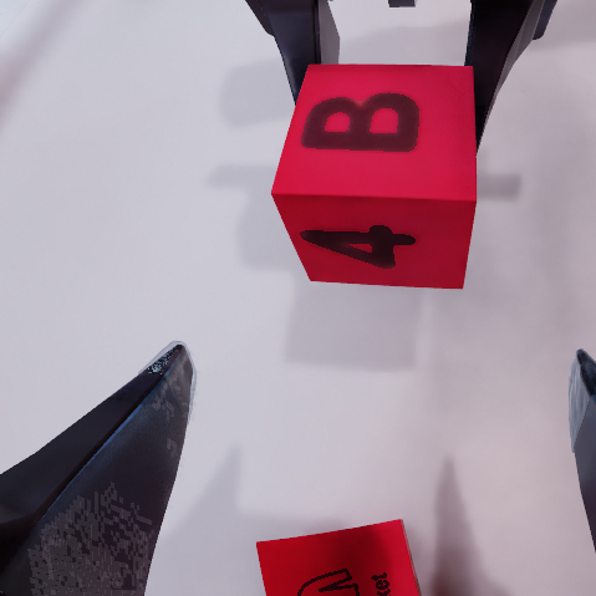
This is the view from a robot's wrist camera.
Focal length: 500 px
Which is at a greater distance from the camera, point (344, 564) or point (284, 326)?
[a] point (344, 564)
[b] point (284, 326)

b

From where the camera stands, is point (582, 554) or point (256, 246) closer?
[a] point (582, 554)
[b] point (256, 246)

a

Tell me if point (222, 473) is nearer to the camera than 50 cm.
[a] No
[b] Yes

b

Check whether the distance from the camera to point (83, 327) exceeds 10 cm.
[a] No
[b] Yes

b

